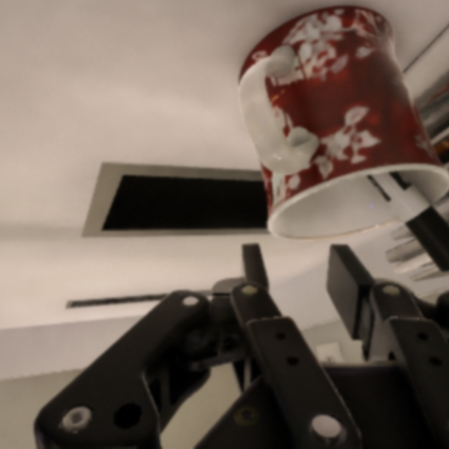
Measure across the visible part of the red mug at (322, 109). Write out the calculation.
Real size ≈ 12.9 cm
Edges: (287, 20), (370, 229)
Apparent size = √((370 - 287)² + (229 - 20)²) = 225 px
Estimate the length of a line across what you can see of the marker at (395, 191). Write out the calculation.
Real size ≈ 1.5 cm
Edges: (385, 200), (409, 181)
Apparent size = √((409 - 385)² + (200 - 181)²) = 31 px
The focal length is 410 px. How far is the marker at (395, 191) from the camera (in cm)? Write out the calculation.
Distance = focal length · real size / apparent size = 410 · 1.5 / 31 = 19.8 cm
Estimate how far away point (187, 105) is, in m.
0.258
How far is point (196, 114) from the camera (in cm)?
26.8
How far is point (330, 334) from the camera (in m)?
0.807
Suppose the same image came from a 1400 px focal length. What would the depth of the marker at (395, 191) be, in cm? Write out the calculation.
Distance = focal length · real size / apparent size = 1400 · 1.5 / 31 = 67.7 cm
